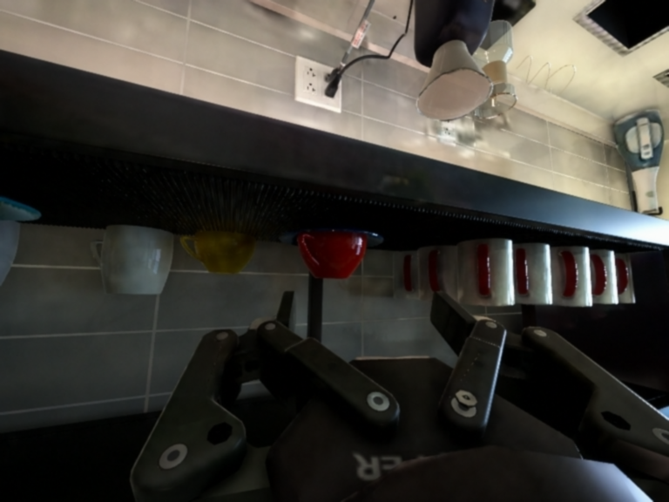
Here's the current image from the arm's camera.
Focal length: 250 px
My fingers vs the white cup near (136, 262): how far apart, left to right? I need it in mm. Reply in plain English.
Roughly 283 millimeters left.
Is the gripper currently to the right of the yellow cup near (220, 258), so that it must move left? True or false?
true
Point (466, 301) vs point (232, 276), closer to tool tip? Reply in plain English.
It's point (466, 301) that's closer.
How far in front of the end effector tip, along its axis, is the white cup near (136, 262)? I need it in mm. Reply in plain English.
I'd say 194 millimeters.
Please say distance from gripper finger tip until point (466, 281). I need it in mm. Reply in plain English.
Close to 319 millimeters.
Estimate depth: the yellow cup near (220, 258). I need it in mm. Reply in plain English.
The camera is 386 millimeters from the yellow cup near (220, 258).
